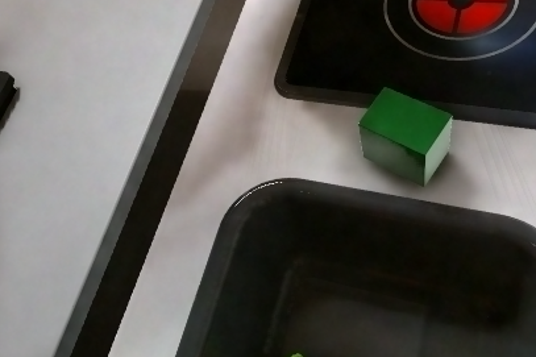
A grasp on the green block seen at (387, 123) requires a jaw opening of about 5 cm.
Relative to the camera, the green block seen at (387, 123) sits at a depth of 29 cm.
